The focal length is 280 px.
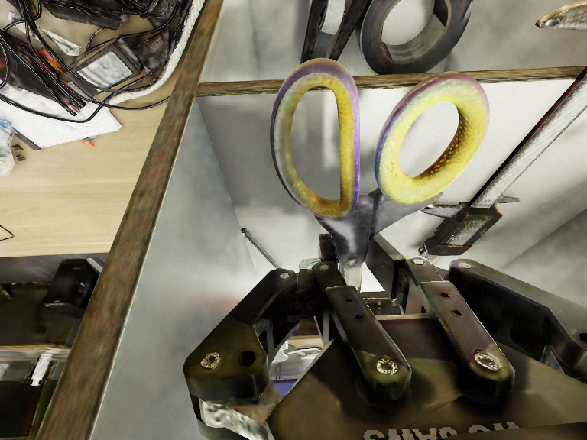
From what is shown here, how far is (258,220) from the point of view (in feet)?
0.744

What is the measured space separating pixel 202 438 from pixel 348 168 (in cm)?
13.9

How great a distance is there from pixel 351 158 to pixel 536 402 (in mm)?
90

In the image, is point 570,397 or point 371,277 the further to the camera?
point 371,277

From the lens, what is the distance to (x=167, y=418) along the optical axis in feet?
0.311

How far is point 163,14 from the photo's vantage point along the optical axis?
1.153 feet

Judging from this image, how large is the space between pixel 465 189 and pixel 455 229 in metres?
0.035

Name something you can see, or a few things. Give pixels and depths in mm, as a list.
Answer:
- digital caliper [463, 233]: 226 mm
- tape dispenser [330, 23]: 315 mm
- hex key [272, 261]: 275 mm
- yellow handled scissors [394, 204]: 132 mm

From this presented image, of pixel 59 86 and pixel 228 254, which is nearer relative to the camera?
pixel 228 254

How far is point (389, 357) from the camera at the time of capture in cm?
7.2

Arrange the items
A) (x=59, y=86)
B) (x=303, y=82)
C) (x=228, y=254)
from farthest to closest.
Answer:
(x=59, y=86), (x=228, y=254), (x=303, y=82)

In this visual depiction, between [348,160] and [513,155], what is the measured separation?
0.415 feet

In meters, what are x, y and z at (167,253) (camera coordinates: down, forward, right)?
(0.012, 0.100, -0.046)

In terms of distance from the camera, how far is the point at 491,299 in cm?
11.4

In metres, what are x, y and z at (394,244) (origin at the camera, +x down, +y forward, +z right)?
(0.024, 0.269, 0.099)

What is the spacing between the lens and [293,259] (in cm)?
28.8

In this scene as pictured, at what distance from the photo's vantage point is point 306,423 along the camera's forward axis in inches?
2.55

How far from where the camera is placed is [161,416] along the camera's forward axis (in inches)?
3.59
